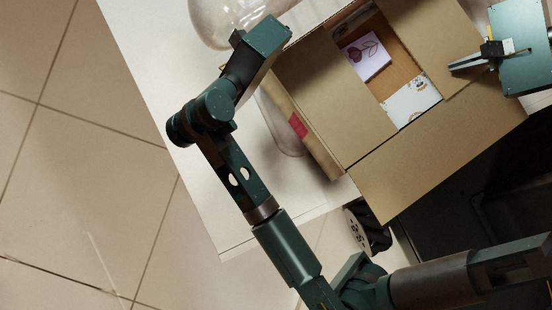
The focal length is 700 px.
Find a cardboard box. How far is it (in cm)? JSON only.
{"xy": [463, 135], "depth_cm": 121.5}
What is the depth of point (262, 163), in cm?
129.9
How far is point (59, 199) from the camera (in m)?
1.999
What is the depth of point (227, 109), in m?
0.863
